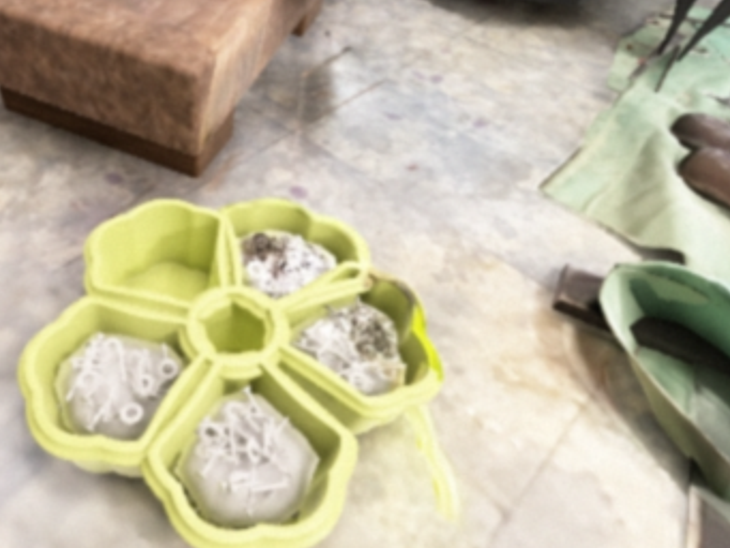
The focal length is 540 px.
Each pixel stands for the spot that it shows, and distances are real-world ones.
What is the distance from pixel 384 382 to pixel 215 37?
24.9 cm

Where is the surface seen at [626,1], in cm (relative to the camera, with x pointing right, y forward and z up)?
(33.6, 88.1, 38.4)

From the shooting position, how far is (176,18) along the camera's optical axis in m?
0.357

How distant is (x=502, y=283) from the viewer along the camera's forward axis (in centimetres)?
45.1

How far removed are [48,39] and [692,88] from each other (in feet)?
2.220

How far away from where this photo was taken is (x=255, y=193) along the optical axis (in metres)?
0.452

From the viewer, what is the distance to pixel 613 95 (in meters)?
0.686

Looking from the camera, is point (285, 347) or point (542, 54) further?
point (542, 54)

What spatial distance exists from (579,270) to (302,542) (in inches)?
12.12

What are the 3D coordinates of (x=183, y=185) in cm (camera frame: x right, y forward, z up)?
(-16.1, 43.8, 7.6)

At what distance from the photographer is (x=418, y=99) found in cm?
60.2

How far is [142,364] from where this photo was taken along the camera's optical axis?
27.8 centimetres

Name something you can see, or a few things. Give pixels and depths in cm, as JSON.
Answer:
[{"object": "lime green tray", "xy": [176, 245], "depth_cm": 36.7}, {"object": "low wooden platform", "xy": [183, 84], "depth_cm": 32.7}]

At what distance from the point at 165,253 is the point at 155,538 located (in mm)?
190

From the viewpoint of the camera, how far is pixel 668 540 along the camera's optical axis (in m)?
0.350

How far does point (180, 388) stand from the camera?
262 millimetres
